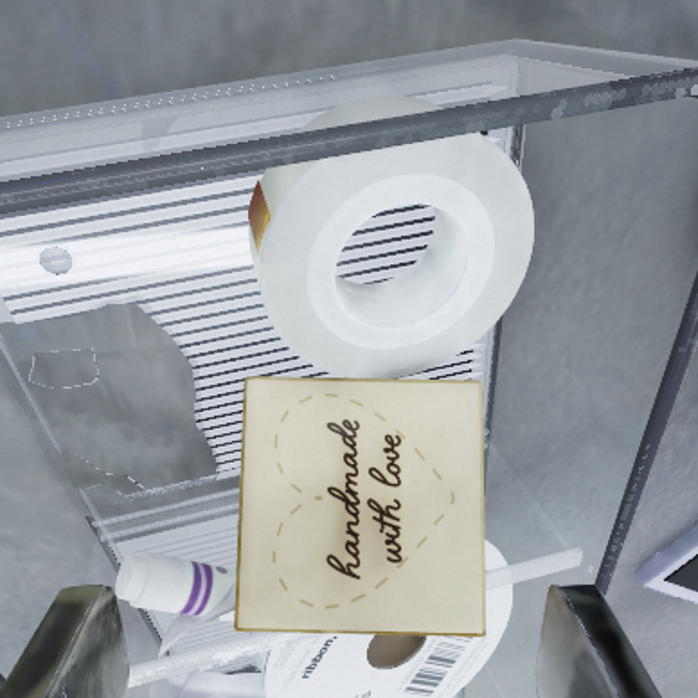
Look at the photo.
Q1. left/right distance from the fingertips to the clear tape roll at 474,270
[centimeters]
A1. 2.8 cm to the right

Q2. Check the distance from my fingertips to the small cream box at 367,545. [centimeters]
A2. Roughly 2.5 cm

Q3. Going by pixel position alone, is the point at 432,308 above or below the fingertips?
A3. Above

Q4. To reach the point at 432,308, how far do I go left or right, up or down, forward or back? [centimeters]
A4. 2.0 cm to the right, 3.8 cm up and 4.1 cm forward

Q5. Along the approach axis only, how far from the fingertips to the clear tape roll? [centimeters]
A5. Roughly 3.9 cm

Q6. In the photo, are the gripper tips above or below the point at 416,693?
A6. Above

